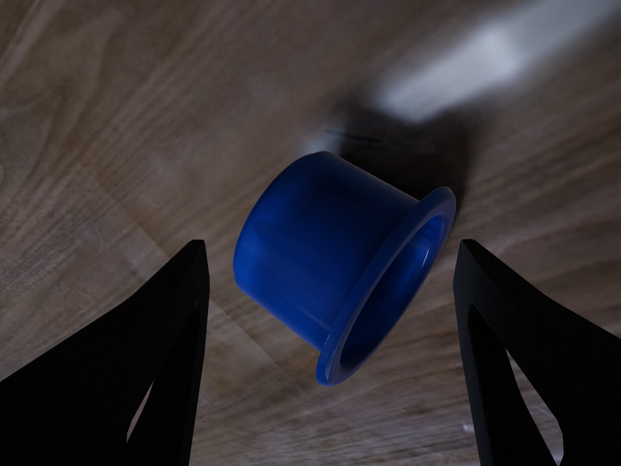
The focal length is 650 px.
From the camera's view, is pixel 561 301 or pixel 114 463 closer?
pixel 114 463

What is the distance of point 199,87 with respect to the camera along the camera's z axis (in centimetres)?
25.1

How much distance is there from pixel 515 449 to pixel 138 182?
0.716ft

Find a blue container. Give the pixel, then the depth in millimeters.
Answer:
(337,282), 193 millimeters

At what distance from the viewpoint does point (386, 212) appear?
20.0 cm

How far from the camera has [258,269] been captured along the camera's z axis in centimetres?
20.8

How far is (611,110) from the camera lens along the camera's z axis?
19.3 cm

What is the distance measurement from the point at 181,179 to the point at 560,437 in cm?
19.9

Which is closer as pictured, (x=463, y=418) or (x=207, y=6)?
(x=207, y=6)

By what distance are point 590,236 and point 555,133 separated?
40mm

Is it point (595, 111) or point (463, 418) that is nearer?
point (595, 111)

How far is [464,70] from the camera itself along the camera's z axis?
8.05 inches

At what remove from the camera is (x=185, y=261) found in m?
0.130

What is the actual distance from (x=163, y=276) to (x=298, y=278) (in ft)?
0.267

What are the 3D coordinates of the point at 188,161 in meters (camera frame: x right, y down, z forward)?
(-0.052, -0.031, 0.276)

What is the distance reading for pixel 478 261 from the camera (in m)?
0.130

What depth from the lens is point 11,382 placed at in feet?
0.283

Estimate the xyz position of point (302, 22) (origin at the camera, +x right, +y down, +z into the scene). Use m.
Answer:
(-0.003, -0.071, 0.218)
